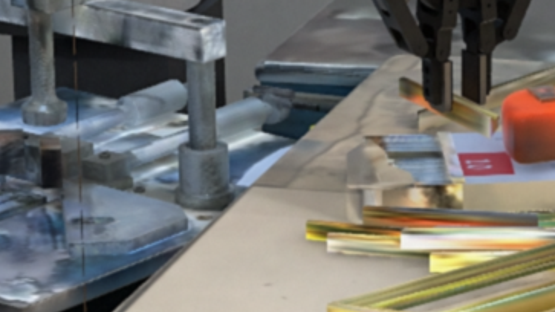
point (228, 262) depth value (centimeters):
287
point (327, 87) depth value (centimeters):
349
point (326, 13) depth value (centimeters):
364
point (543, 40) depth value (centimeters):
354
